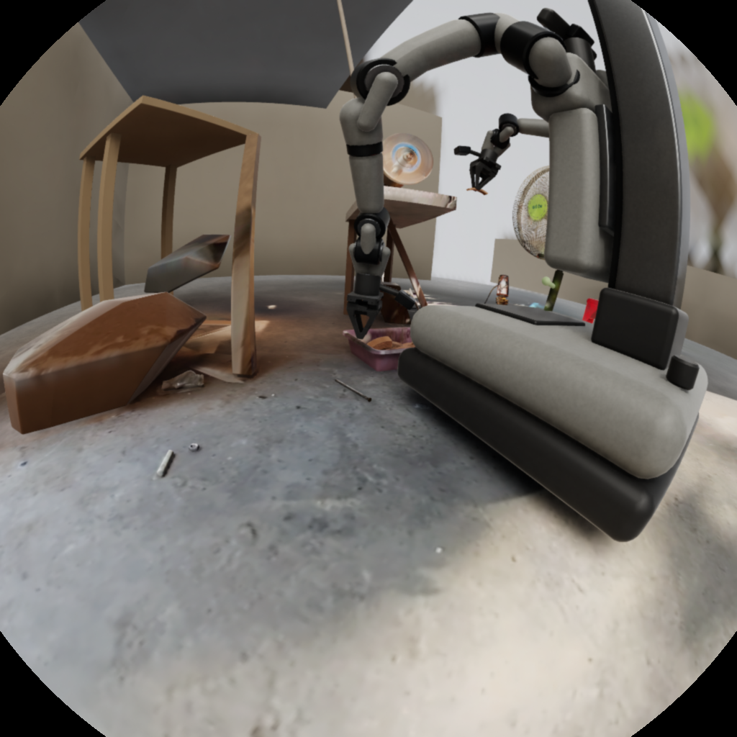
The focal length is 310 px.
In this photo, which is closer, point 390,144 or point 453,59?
point 453,59

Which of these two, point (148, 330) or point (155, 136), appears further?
point (155, 136)

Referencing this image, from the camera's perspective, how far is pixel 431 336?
487 mm

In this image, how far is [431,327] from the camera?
0.488 m

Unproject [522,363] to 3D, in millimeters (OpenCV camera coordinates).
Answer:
(179, -5, 334)

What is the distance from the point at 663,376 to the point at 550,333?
180 mm

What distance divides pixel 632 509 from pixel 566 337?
0.257 metres

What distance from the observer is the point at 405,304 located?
651 mm

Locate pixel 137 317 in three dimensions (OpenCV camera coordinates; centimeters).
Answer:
(-44.6, -9.9, 48.2)

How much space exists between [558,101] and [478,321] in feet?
1.345

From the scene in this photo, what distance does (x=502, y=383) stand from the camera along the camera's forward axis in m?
0.363

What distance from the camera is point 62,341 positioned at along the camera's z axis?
361 mm

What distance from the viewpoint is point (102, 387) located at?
1.376 feet

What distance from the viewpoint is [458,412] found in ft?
1.415

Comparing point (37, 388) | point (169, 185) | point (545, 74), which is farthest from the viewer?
point (169, 185)

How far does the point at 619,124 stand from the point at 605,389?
0.429 m

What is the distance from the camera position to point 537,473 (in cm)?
30.6
